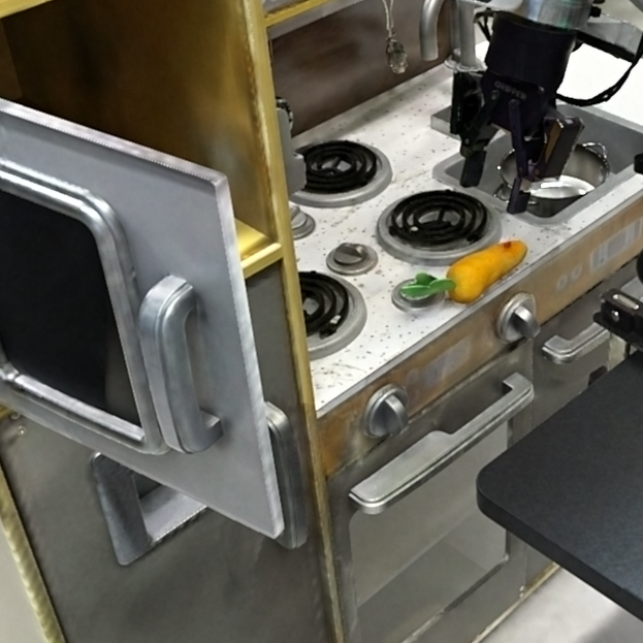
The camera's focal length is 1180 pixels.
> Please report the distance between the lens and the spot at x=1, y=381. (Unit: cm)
The spot at x=1, y=381 sits about 75.7 cm away.
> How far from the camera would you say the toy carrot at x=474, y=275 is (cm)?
About 112.1 cm.
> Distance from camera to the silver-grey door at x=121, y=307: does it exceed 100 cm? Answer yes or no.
no
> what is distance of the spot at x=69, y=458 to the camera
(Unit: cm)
The spot at x=69, y=458 sits about 87.8 cm away.
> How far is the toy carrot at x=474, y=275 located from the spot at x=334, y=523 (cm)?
approx 27.9 cm
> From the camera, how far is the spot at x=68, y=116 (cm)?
Close to 110.9 cm.
